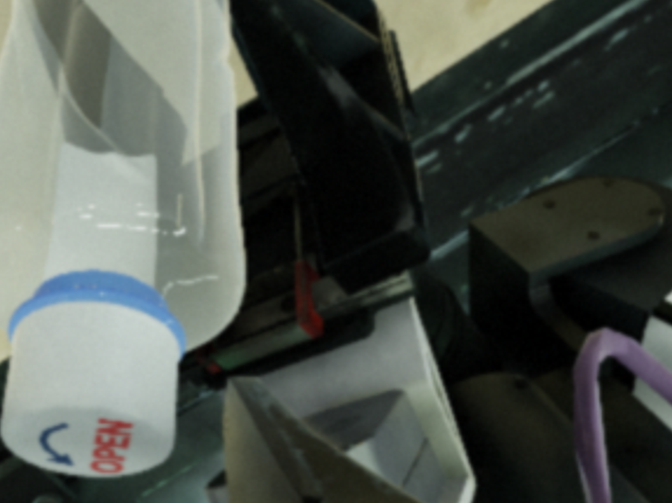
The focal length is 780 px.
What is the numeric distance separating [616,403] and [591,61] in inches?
9.45

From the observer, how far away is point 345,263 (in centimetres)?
18.0

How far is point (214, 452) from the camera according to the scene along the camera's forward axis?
1.536ft

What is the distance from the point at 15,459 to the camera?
0.375 metres

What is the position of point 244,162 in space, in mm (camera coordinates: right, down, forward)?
(-30, -28, 250)

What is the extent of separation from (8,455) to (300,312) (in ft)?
0.890

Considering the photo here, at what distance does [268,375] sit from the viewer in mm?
207

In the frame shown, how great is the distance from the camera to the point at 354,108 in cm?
19.1

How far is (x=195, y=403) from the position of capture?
0.439 m

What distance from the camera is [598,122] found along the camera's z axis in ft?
1.550

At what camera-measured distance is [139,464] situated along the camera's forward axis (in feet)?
0.428

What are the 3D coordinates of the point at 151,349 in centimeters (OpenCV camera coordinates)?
(-3.1, 1.6, 12.5)
